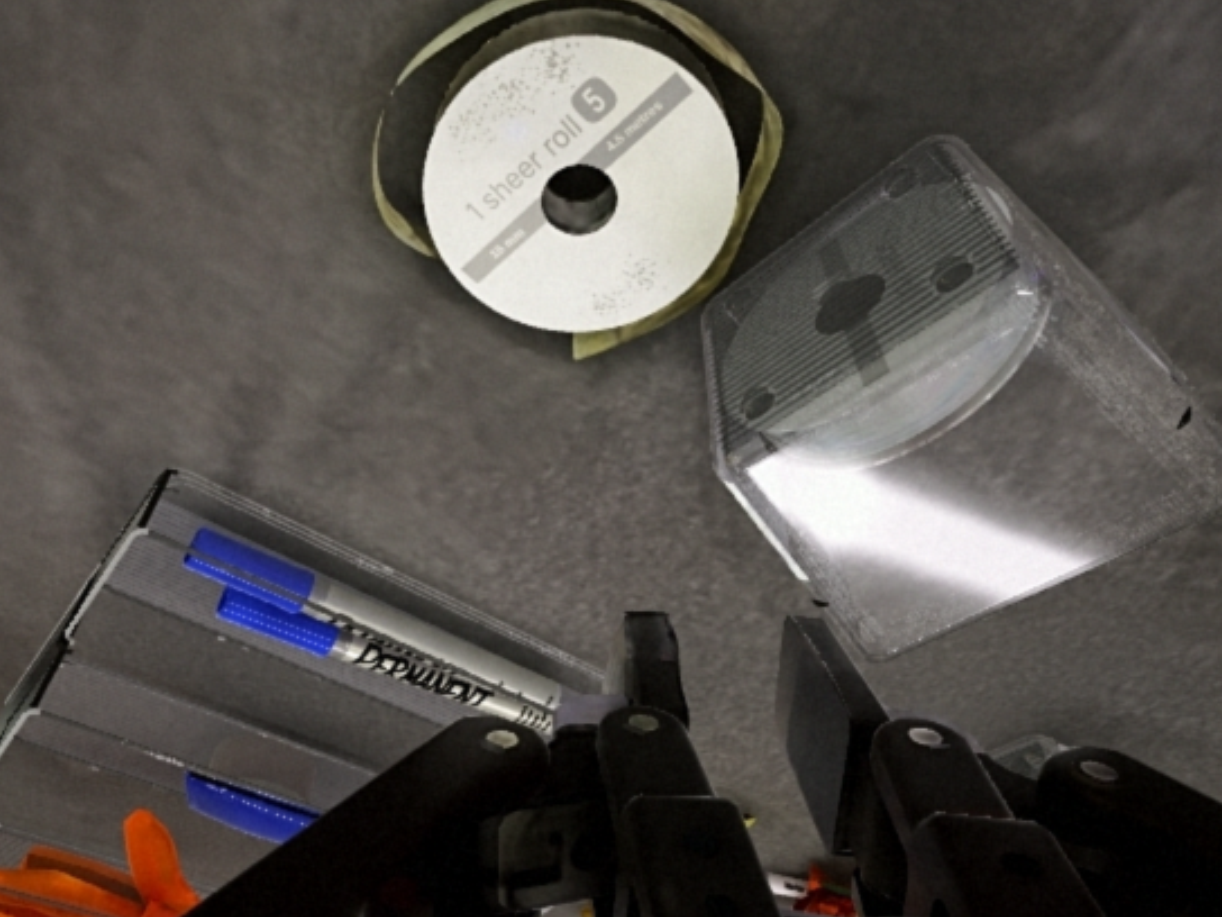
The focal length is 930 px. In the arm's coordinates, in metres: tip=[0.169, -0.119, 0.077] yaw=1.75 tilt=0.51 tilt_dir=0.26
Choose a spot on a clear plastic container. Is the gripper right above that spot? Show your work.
Clear plastic container: at (1007, 385)
Where the gripper would land: (660, 281)
Error right in the image ~ 0.066 m
Error up in the image ~ 0.017 m (measured parallel to the ground, though from here the point appears below the landing spot)
Image right, in the arm's axes = (cos(yaw), sin(yaw)) = (cos(1.75), sin(1.75)) = (-0.178, 0.984)
Image up, in the arm's axes = (-sin(yaw), cos(yaw)) = (-0.984, -0.178)
Move = error right * image right + error up * image up = 0.066 * (-0.178, 0.984) + 0.017 * (-0.984, -0.178) = (-0.028, 0.062) m
Target = tip + move = (0.169, -0.119) + (-0.028, 0.062) = (0.141, -0.057) m
Length of the move = sqrt((-0.028)**2 + 0.062**2) = 0.068 m
Lined up (within 0.02 m)? 0.068 >= 0.02, so no
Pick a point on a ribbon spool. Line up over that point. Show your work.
Ribbon spool: at (531, 84)
Where the gripper would land: (660, 281)
Error right in the image ~ -0.037 m
Error up in the image ~ 0.053 m
Image right, in the arm's axes = (cos(yaw), sin(yaw)) = (cos(1.75), sin(1.75)) = (-0.178, 0.984)
Image up, in the arm's axes = (-sin(yaw), cos(yaw)) = (-0.984, -0.178)
Move = error right * image right + error up * image up = -0.037 * (-0.178, 0.984) + 0.053 * (-0.984, -0.178) = (-0.046, -0.046) m
Target = tip + move = (0.169, -0.119) + (-0.046, -0.046) = (0.123, -0.165) m
Length of the move = sqrt((-0.046)**2 + (-0.046)**2) = 0.065 m
Lined up already (within 0.02 m)? 0.065 >= 0.02, so no
